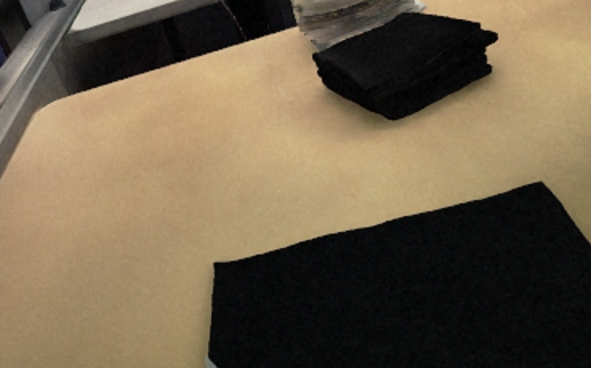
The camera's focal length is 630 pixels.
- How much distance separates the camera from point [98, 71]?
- 1566 millimetres.
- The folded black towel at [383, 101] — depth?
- 770 millimetres.
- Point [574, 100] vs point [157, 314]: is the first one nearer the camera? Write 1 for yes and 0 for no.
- 0
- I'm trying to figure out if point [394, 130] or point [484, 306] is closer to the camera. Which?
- Point [484, 306].
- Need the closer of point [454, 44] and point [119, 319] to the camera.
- Point [119, 319].
